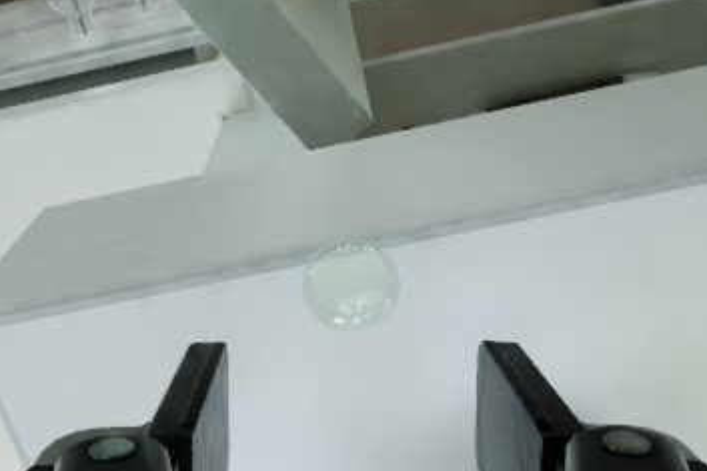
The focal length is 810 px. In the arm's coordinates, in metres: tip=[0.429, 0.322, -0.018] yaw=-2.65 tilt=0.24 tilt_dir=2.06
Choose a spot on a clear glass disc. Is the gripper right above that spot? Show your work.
Clear glass disc: pixel (359, 293)
Where the gripper would land: (346, 319)
Offset right in the image ≈ 0.002 m
Offset up in the image ≈ 0.007 m
Image right, in the arm's axes = (cos(yaw), sin(yaw)) = (cos(-2.65), sin(-2.65)) = (-0.882, -0.472)
Image up, in the arm's axes = (-sin(yaw), cos(yaw)) = (0.472, -0.882)
Move = offset right * image right + offset up * image up = 0.002 * (-0.882, -0.472) + 0.007 * (0.472, -0.882) = (0.002, -0.007) m
Target = tip + move = (0.429, 0.322) + (0.002, -0.007) = (0.431, 0.315) m
Distance to move = sqrt(0.002^2 + (-0.007)^2) = 0.007 m
Lined up (within 0.02 m)? 0.007 < 0.02, so yes
